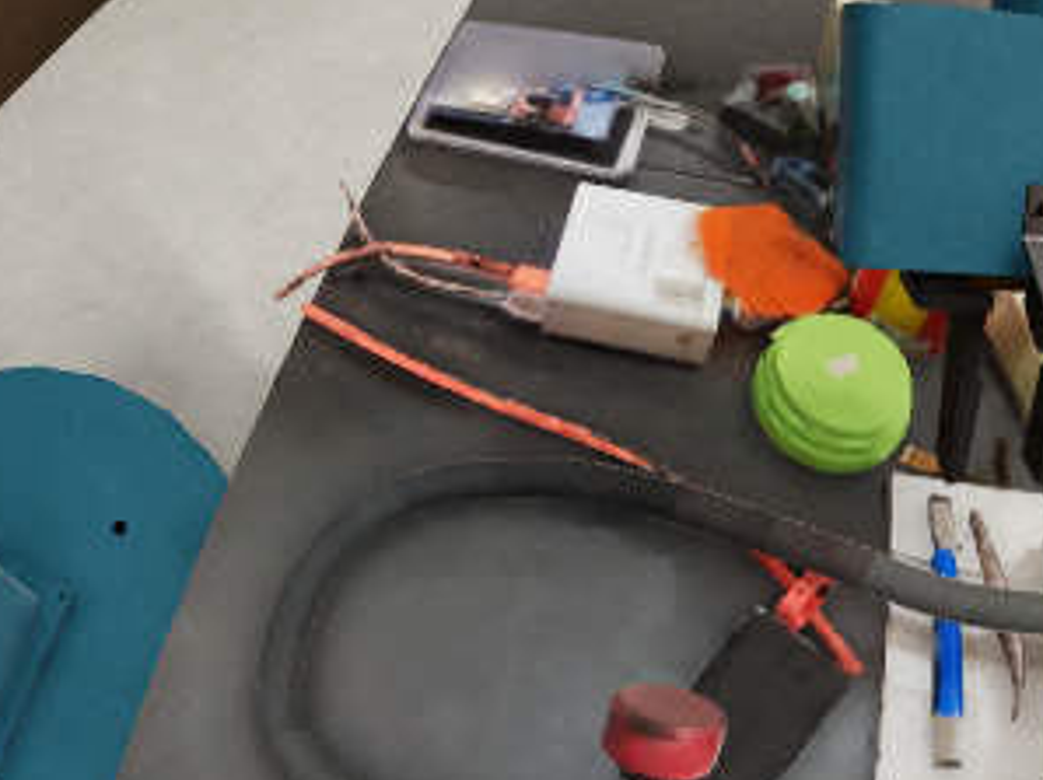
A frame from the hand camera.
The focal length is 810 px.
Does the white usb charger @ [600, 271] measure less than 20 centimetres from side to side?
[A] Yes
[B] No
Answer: A
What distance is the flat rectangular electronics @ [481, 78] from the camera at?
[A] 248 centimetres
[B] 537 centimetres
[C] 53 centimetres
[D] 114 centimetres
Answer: C
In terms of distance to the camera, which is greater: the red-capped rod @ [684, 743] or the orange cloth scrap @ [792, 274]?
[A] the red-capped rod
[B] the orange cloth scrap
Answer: B
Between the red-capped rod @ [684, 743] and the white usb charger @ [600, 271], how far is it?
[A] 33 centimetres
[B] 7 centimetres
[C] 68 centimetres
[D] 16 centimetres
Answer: A
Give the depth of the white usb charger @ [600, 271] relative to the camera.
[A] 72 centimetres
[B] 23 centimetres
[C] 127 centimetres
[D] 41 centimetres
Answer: D
